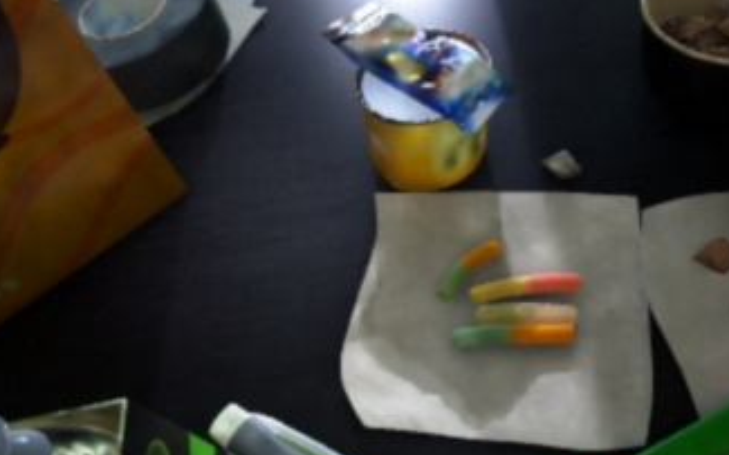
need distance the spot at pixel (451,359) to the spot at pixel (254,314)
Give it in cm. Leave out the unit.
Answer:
13.1
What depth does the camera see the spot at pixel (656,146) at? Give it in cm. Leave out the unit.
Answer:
35.3
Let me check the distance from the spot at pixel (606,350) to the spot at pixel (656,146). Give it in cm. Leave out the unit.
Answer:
15.7
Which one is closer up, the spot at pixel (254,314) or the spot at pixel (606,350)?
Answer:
spot at pixel (606,350)
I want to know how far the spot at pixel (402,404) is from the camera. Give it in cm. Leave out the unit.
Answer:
26.6
